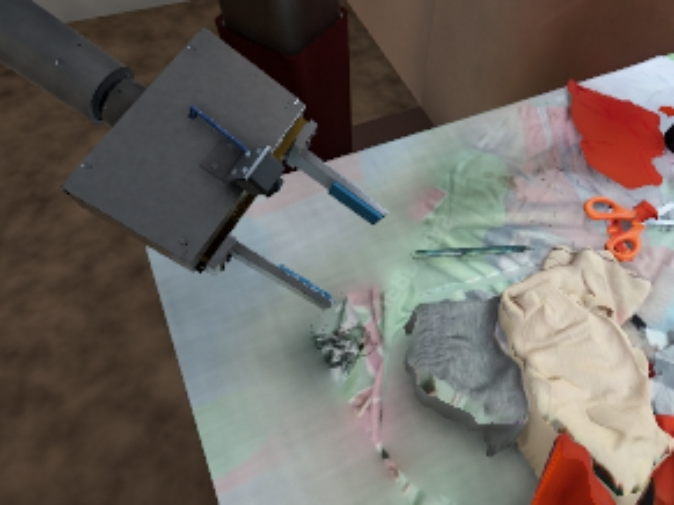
Q: I'd like the distance from the camera to the grey cloth at pixel (464, 385).
(A) 0.582 m
(B) 0.937 m
(C) 0.361 m
A: C
Q: Camera-to-point (91, 193) range?
(A) 0.291 m
(B) 0.545 m
(C) 0.156 m
A: A
Q: how far point (91, 193) from the grey cloth at pixel (464, 385)
(A) 0.204 m
(B) 0.133 m
(C) 0.311 m
(D) 0.474 m
A: C
Q: point (158, 320) vs point (610, 397), which is further away
(A) point (610, 397)
(B) point (158, 320)
A: B
Q: Taking 0.13 m as the threshold, is point (248, 133) beyond it from the camera?
(A) No
(B) Yes
A: B
Q: Camera distance of point (631, 135)?
(A) 1.109 m
(B) 0.557 m
A: B
Q: the depth at point (38, 355)?
(A) 1.933 m
(B) 1.321 m
A: B
